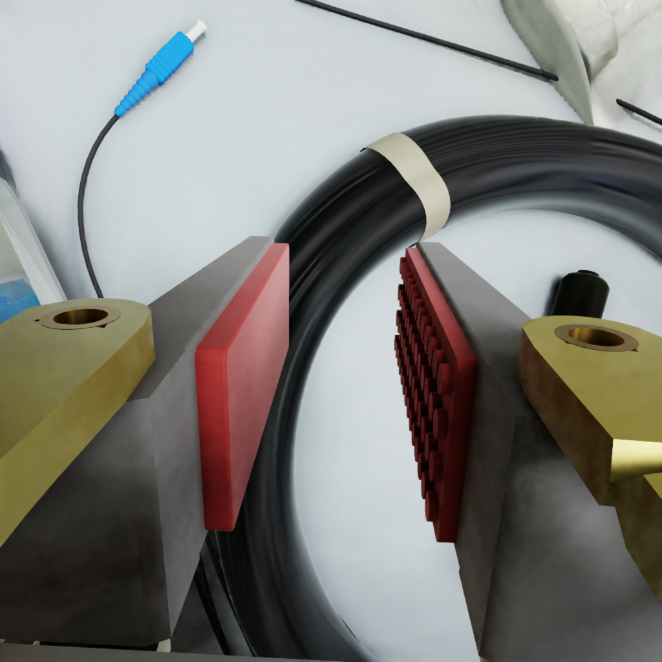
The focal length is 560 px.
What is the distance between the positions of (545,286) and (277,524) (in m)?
0.18

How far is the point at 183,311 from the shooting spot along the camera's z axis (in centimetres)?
6.1

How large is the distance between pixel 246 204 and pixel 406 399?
0.20 metres

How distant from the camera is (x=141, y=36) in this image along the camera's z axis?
0.26 meters

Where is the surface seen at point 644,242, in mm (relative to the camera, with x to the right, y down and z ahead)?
(162, -46, 288)

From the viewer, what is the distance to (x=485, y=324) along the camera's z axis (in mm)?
60

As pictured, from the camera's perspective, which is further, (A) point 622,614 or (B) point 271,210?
(B) point 271,210

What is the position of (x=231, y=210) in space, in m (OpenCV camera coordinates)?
(-0.047, -0.057, 0.262)

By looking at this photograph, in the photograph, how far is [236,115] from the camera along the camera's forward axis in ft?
0.87

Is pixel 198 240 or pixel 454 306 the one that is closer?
pixel 454 306

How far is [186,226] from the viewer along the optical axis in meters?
0.26

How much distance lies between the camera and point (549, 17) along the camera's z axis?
10.44 inches

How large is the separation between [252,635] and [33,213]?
19.8 centimetres

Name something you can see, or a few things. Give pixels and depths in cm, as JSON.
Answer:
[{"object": "blue fiber connector", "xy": [153, 75], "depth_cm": 25.1}]

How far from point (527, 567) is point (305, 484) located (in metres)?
0.22

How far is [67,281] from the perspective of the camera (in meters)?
0.25

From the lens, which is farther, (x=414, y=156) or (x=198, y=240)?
(x=198, y=240)

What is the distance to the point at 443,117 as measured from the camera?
0.28 metres
